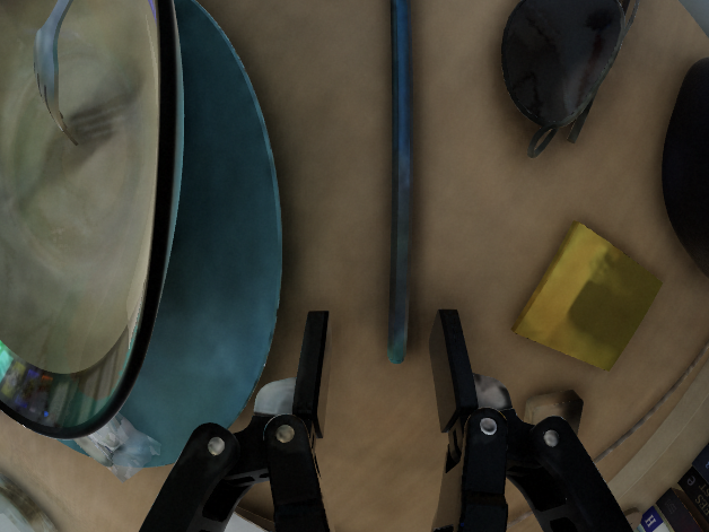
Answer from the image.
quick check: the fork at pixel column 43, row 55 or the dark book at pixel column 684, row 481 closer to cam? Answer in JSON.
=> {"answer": "fork"}
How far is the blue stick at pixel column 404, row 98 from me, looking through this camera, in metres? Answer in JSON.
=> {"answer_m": 0.111}
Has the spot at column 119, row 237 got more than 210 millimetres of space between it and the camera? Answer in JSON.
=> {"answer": false}
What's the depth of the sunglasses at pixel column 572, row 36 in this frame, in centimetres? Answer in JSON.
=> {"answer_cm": 8.8}
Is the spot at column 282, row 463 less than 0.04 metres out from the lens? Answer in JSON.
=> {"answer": false}
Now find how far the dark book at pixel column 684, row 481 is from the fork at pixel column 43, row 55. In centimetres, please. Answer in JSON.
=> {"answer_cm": 42.4}
